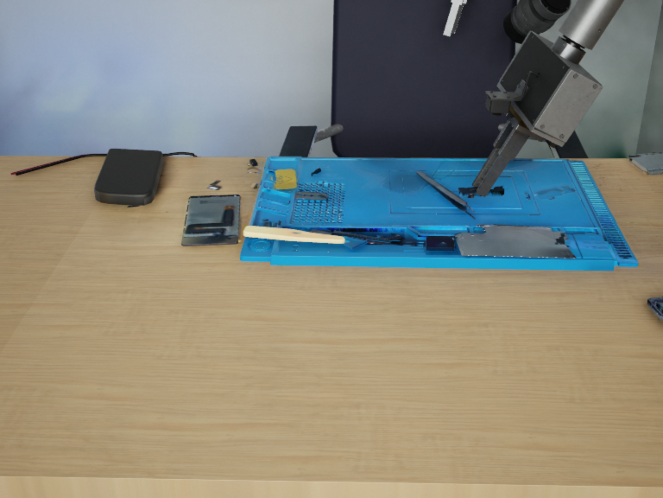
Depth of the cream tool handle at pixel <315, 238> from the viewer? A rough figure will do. 40 inches
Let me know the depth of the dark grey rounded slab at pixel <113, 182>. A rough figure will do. 45 inches
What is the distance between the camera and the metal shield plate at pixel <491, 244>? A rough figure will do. 39 inches
